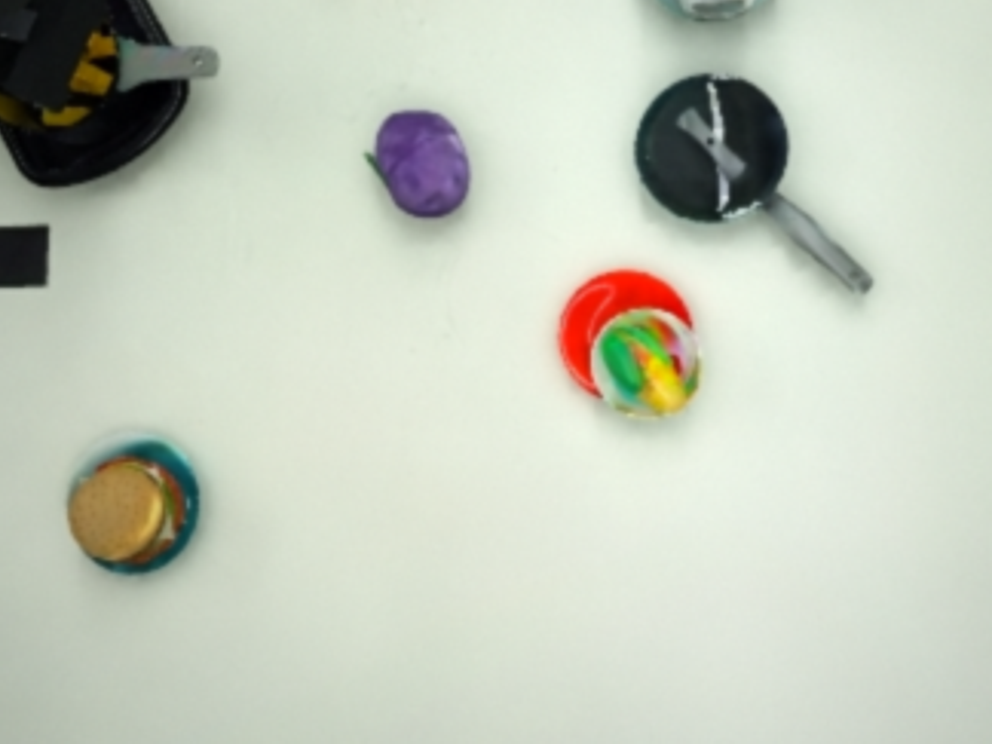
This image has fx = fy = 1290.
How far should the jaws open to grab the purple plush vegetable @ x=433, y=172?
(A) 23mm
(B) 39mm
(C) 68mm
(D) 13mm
C
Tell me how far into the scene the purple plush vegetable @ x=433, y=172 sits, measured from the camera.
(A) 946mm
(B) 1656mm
A
